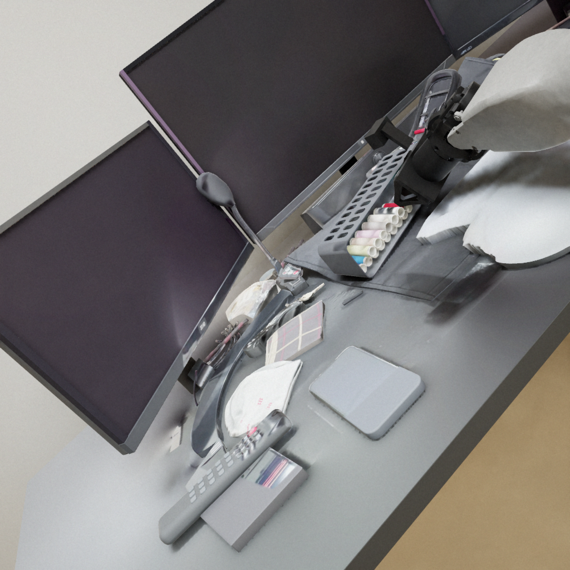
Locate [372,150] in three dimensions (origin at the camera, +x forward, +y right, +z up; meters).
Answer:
(1.110, 0.187, 0.286)

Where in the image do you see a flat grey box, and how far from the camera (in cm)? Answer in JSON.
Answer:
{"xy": [268, 496], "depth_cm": 55.4}

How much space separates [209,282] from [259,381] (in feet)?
0.720

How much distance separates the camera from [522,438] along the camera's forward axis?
1332 millimetres

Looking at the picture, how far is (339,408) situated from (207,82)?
0.663 metres

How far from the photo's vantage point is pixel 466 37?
116.3 centimetres

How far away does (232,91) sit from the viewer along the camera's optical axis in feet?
3.222

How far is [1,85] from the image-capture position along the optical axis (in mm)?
1060

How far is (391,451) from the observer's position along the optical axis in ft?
1.674

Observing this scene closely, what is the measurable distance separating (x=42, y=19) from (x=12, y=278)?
729 mm

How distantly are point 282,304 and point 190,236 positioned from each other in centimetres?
20.8

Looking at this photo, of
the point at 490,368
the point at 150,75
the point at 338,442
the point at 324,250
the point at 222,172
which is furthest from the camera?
the point at 222,172

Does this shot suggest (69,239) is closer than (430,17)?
Yes

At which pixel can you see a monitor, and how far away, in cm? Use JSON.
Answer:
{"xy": [77, 294], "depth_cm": 68.1}

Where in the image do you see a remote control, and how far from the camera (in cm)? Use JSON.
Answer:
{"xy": [231, 471], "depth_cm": 61.2}

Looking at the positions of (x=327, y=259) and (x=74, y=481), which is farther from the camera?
(x=74, y=481)

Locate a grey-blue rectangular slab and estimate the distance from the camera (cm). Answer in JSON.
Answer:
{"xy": [391, 387], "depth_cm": 56.5}

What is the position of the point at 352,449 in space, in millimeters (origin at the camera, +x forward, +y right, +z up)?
(549, 71, -173)

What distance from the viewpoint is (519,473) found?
4.139 ft

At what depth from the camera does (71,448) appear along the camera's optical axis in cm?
112.0

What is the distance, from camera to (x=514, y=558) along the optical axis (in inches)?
43.95
